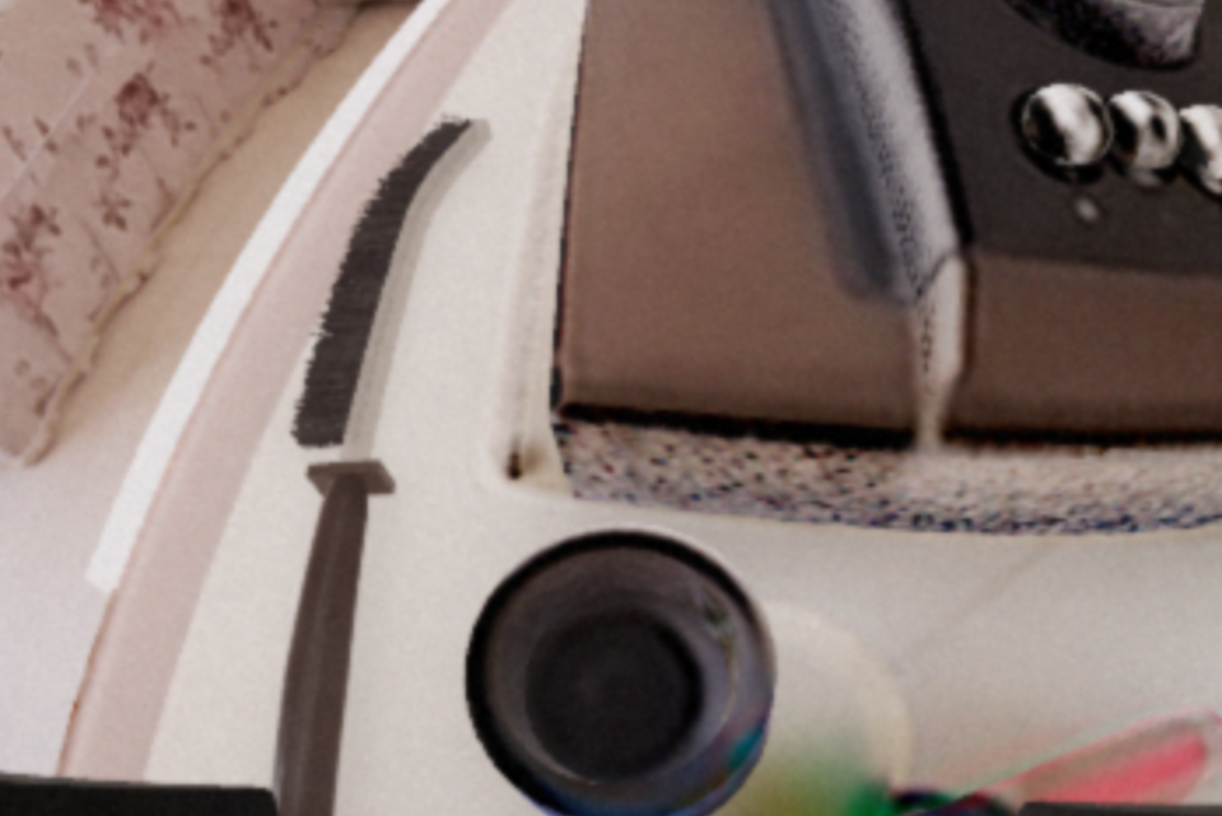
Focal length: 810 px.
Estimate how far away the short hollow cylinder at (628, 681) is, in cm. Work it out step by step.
True size ≈ 5.6 cm
Endpoints: (514, 567), (738, 791)
Apparent size = √((738 - 514)² + (791 - 567)²) = 317 px
Depth = focal length × true size / apparent size = 810 × 5.6 / 317 = 14.3 cm
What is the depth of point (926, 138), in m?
0.143
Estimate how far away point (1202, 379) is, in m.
0.134
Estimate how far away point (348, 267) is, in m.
0.193
